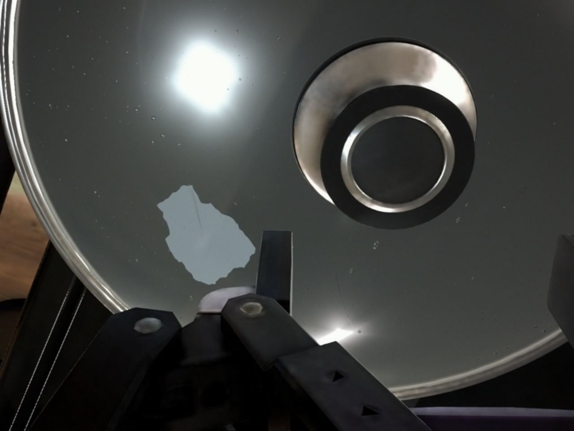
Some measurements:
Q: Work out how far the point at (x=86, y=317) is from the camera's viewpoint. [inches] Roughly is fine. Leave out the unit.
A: 14
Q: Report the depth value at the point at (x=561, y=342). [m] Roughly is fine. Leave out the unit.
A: 0.28
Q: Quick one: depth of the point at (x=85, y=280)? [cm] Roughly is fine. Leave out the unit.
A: 26
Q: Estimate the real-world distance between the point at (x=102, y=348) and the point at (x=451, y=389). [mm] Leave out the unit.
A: 213
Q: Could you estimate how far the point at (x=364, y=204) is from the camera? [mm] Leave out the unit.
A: 198
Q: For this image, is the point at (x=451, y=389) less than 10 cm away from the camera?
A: No
